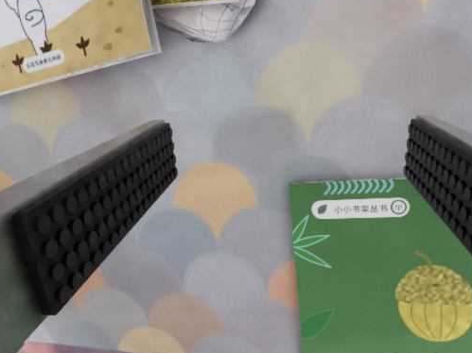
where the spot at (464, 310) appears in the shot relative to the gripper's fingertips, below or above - below
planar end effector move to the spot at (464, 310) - right by 10.6 centimeters, down by 11.3 centimeters
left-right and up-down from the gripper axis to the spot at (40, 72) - left by 16.2 centimeters, up by 1.7 centimeters
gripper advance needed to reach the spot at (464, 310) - 4.6 centimeters
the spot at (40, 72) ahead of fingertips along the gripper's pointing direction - 10.2 centimeters
